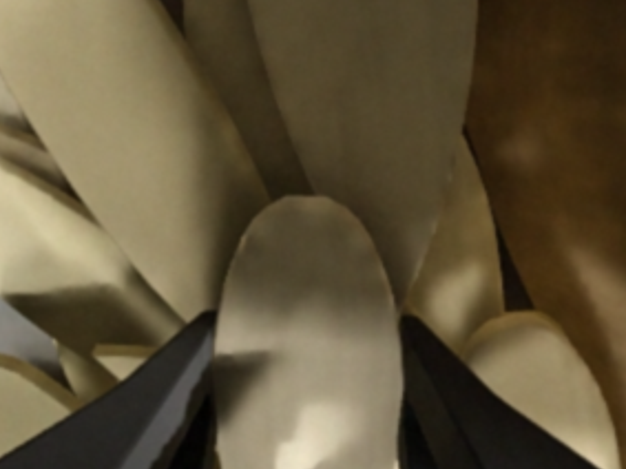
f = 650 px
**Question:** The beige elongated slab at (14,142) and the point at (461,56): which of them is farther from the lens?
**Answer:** the beige elongated slab at (14,142)

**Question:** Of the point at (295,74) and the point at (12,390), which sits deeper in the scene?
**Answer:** the point at (12,390)

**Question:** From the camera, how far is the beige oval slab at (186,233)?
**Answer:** approximately 10.9 cm

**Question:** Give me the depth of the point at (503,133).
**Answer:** approximately 11.3 cm

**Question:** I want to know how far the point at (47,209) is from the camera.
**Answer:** approximately 12.6 cm

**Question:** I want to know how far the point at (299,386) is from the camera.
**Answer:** approximately 10.6 cm

